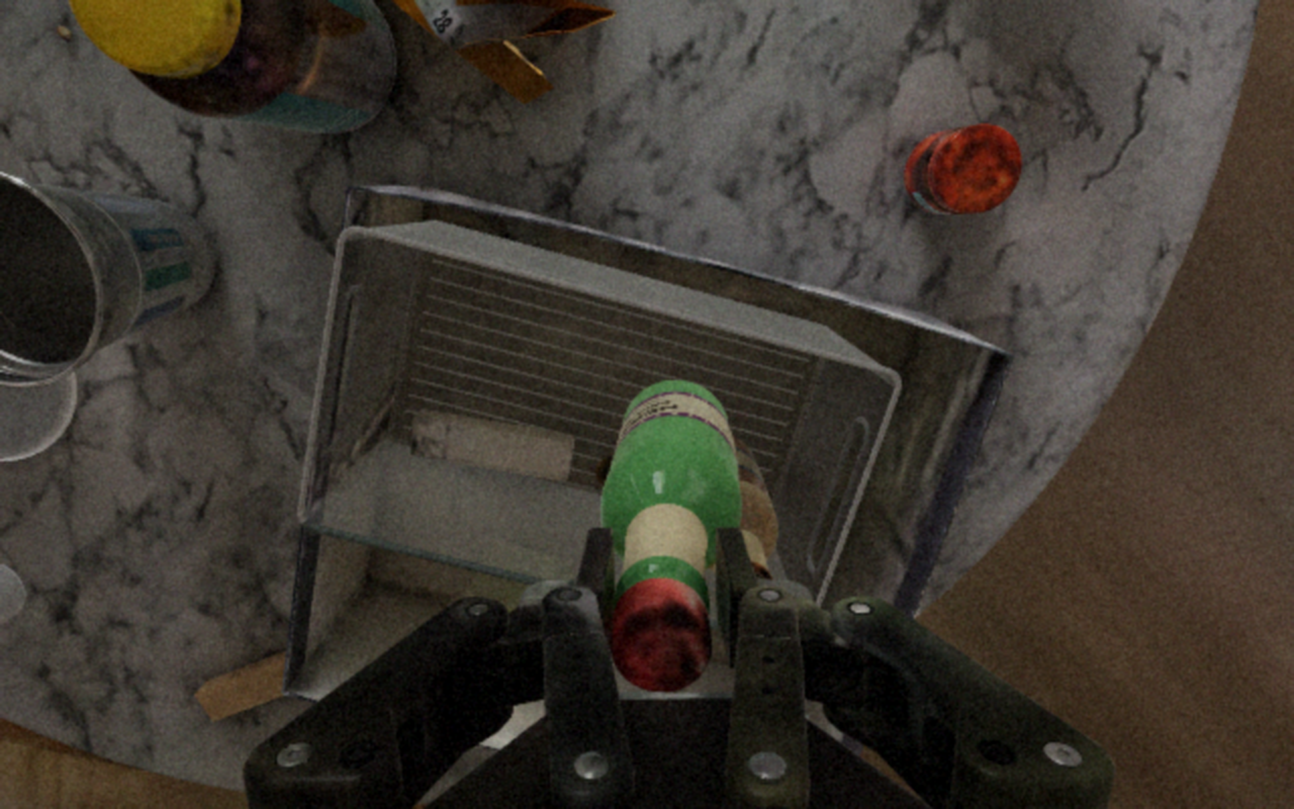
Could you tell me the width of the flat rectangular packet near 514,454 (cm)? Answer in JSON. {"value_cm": 2.9}
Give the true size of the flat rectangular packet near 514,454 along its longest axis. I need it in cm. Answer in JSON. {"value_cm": 9.7}
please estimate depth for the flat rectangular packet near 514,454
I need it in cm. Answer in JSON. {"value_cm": 46.5}
